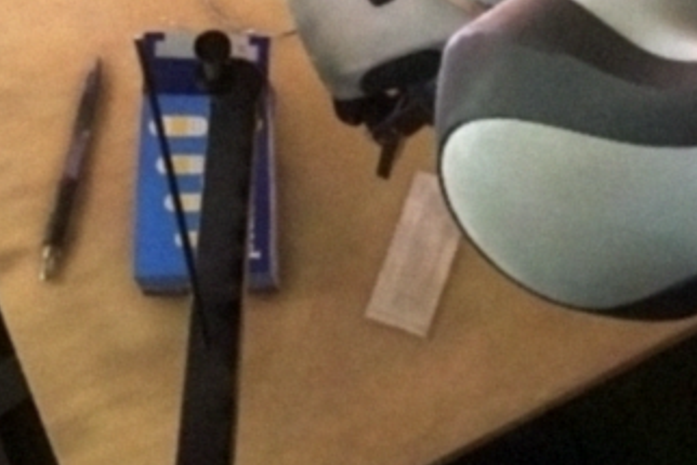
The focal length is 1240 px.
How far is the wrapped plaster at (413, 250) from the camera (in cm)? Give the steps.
True span: about 3.4 cm
Opposite edges: (392, 243), (450, 263)
Span in pixels = sqrt((450 - 392)^2 + (263 - 243)^2) = 61 px
Depth = focal length * true span / span in pixels = 1240 * 3.4 / 61 = 69.1 cm
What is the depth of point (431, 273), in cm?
68.7
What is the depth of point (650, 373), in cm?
144.4
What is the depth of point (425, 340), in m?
0.671
